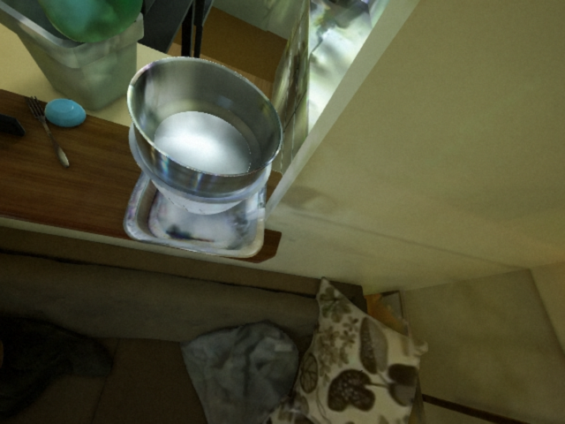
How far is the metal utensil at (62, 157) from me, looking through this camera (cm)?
about 49.2 cm
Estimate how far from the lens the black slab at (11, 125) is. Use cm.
about 45.5 cm
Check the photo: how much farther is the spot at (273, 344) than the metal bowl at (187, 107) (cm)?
about 41.5 cm
